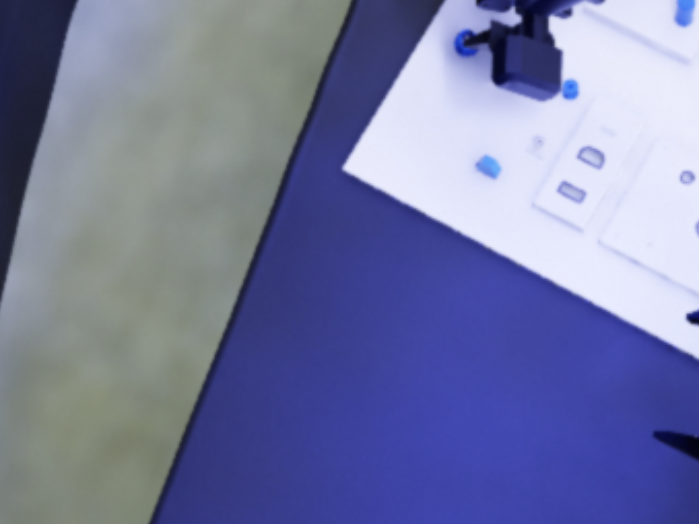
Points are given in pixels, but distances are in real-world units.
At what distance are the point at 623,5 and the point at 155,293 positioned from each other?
916 millimetres

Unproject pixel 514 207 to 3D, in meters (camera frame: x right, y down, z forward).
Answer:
(0.142, -0.047, 2.211)

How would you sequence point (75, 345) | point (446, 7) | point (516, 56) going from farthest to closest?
point (75, 345), point (446, 7), point (516, 56)

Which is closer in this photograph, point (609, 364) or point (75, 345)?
point (609, 364)

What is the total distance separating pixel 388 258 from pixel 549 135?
0.583ft

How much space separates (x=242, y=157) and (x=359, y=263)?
85.2 cm

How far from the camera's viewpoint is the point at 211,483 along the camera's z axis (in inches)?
84.75

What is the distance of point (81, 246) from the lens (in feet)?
9.891

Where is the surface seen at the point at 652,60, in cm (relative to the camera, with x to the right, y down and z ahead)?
(26.5, -17.6, 224.6)

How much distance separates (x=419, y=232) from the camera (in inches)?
87.17

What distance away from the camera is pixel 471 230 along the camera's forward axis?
2206mm

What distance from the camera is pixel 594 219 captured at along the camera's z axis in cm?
220.4

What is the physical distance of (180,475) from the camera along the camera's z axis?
2.157 m

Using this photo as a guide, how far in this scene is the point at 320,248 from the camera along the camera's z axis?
221.3 centimetres

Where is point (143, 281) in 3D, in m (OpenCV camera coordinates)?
(-0.241, 0.023, 2.998)

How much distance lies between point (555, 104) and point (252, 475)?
419 mm

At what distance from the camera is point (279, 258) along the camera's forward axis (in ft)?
7.255

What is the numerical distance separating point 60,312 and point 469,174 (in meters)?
0.896

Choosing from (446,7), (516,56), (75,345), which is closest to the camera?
(516,56)

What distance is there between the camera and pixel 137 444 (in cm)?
293.8

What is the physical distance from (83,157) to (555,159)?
3.163ft

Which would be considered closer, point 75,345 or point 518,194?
point 518,194
